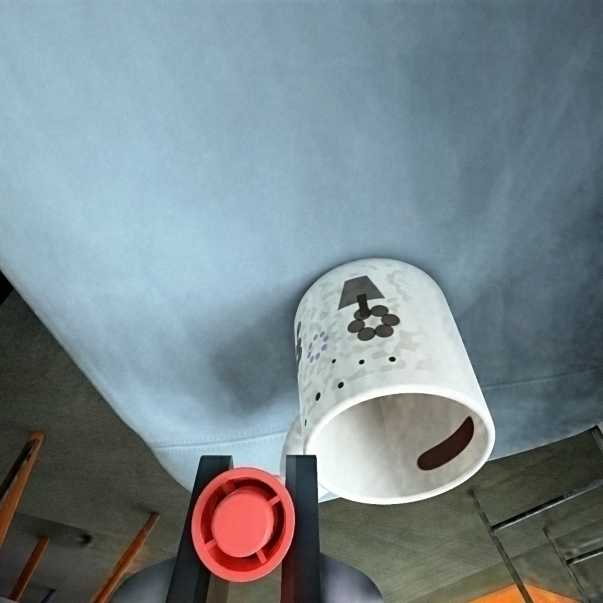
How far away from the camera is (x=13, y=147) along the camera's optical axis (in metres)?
0.217

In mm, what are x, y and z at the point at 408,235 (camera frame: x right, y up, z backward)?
(61, 38, -252)

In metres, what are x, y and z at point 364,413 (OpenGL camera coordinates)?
(0.040, -0.071, -0.279)

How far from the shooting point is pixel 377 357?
195 mm

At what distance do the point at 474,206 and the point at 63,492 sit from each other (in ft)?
5.958

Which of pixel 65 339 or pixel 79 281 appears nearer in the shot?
pixel 79 281

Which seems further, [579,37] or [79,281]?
[79,281]

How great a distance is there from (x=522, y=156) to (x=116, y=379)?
0.299 m

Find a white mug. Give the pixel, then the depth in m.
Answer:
(393, 323), 0.211 m

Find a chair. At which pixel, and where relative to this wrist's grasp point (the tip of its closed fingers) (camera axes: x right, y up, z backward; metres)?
(555, 502), offset (0.791, -0.573, -1.244)

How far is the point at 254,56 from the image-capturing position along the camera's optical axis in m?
0.193

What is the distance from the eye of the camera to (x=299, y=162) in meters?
0.225

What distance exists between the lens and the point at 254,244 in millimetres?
254

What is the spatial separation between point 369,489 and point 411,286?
11.0cm

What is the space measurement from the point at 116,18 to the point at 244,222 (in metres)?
0.106

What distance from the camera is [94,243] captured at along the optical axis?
0.821ft

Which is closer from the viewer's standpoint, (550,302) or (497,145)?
(497,145)

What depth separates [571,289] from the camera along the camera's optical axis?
0.274m

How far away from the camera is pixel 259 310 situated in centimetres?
28.3
